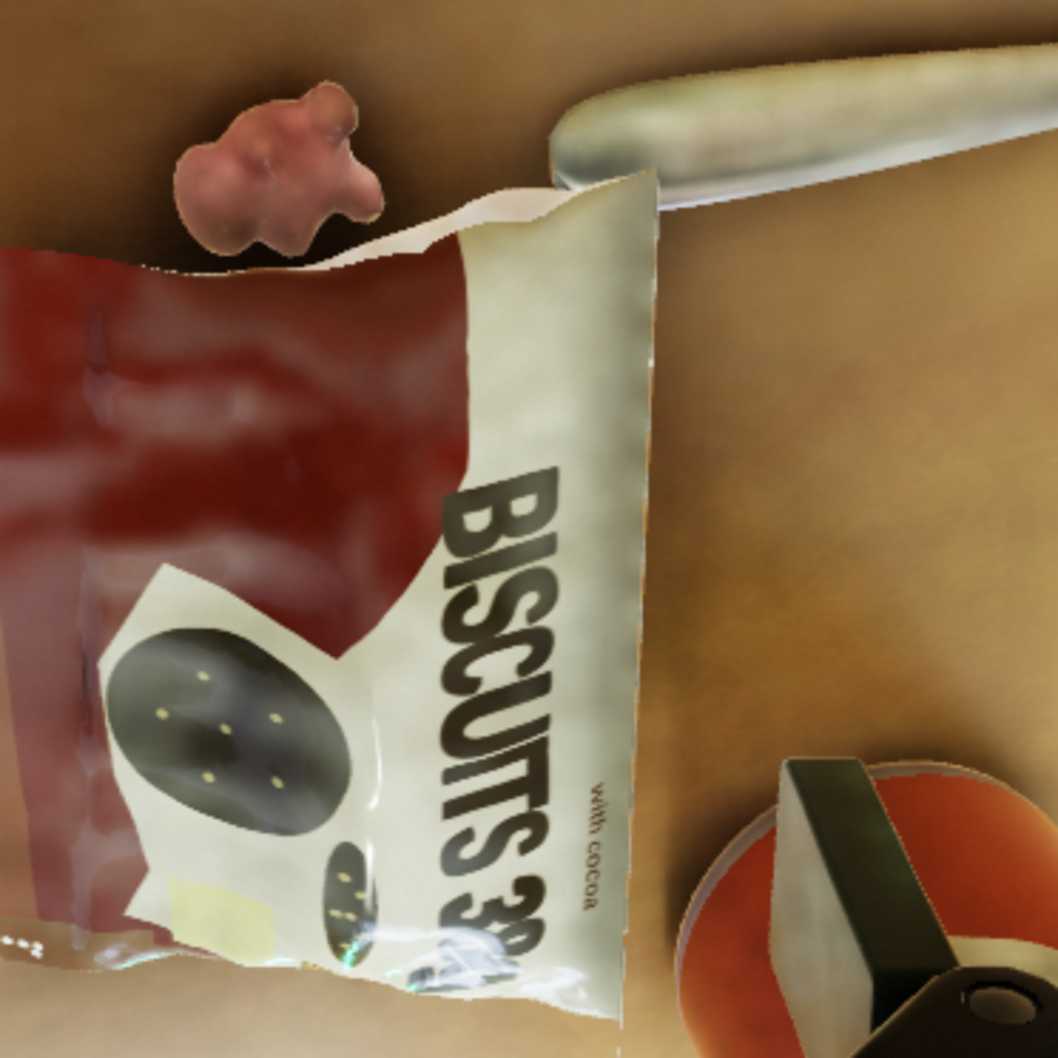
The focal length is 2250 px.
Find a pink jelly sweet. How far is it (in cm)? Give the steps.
Pixel: (277, 169)
Endpoints: (182, 217), (352, 153)
Size in pixels = √((352 - 182)² + (217 - 153)²) = 182 px
Actual size ≈ 1.9 cm
Distance = focal length × actual size / size in pixels = 2250 × 1.9 / 182 = 23.5 cm
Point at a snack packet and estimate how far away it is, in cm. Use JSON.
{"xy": [217, 513], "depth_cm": 21.7}
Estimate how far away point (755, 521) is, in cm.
26.3
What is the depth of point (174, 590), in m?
0.223
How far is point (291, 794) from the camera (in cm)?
22.7
